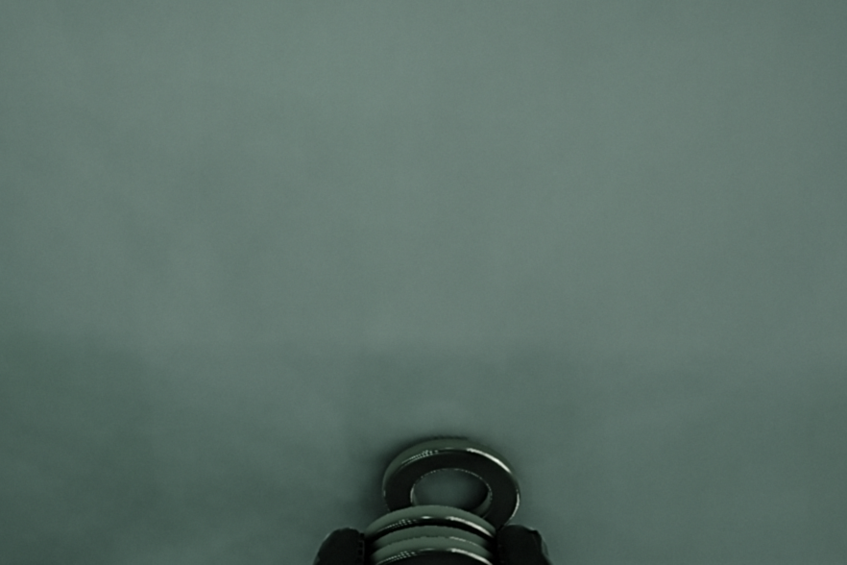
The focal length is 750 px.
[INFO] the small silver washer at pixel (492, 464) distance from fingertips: 1.5 centimeters
